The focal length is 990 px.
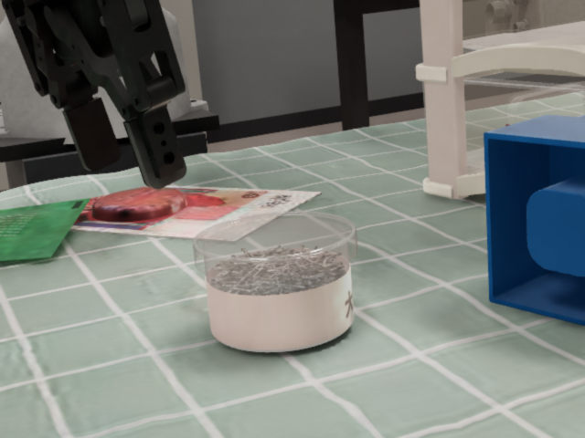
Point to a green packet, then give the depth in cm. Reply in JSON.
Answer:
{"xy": [41, 241], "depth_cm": 48.4}

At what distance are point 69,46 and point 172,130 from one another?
0.065m

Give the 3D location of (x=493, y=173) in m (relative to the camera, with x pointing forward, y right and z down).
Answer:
(0.354, 0.072, -0.016)

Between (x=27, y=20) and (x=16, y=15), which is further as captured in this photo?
(x=16, y=15)

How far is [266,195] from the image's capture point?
547 millimetres

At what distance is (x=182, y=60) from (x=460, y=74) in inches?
14.57

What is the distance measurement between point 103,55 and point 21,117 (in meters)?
0.289

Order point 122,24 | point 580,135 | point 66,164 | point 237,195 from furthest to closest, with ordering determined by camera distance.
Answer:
point 66,164 → point 237,195 → point 122,24 → point 580,135

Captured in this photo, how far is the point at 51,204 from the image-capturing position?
54.4cm

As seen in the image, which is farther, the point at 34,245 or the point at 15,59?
the point at 15,59

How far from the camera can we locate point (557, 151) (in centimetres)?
37.2

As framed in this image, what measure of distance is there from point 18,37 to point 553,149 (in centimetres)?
31.6

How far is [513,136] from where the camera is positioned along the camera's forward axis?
0.340m

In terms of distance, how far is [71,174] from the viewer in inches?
29.15

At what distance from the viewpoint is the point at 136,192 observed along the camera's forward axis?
1.802 feet

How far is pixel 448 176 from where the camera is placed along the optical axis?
0.511 m

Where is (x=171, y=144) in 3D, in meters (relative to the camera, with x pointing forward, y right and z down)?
(0.491, -0.060, -0.037)

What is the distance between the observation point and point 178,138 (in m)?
0.766
